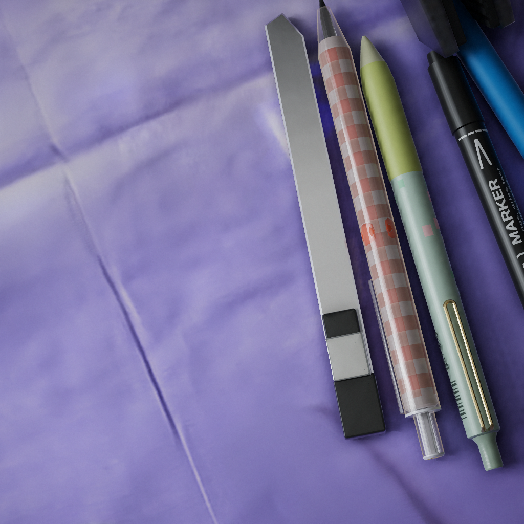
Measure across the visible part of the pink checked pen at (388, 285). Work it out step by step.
Actual span: about 13.8 cm
Edge pixels: (319, 7), (432, 458)
Span in the image = sqrt((432 - 319)^2 + (458 - 7)^2) = 465 px
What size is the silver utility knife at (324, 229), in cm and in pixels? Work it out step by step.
Actual span: about 13.0 cm
Edge pixels: (281, 13), (365, 436)
Span in the image = sqrt((365 - 281)^2 + (436 - 13)^2) = 431 px
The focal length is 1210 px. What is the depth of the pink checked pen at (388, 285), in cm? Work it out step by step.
Depth = focal length * actual span / span in the image = 1210 * 13.8 / 465 = 35.9 cm
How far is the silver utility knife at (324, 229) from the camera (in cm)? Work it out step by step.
Depth = focal length * actual span / span in the image = 1210 * 13.0 / 431 = 36.5 cm
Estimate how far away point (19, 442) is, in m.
0.349
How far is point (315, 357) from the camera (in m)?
0.350
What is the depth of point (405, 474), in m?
0.340
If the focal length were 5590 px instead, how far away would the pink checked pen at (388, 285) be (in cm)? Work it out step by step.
Depth = focal length * actual span / span in the image = 5590 * 13.8 / 465 = 165.9 cm
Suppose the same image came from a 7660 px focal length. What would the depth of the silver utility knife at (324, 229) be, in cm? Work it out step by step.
Depth = focal length * actual span / span in the image = 7660 * 13.0 / 431 = 231.0 cm
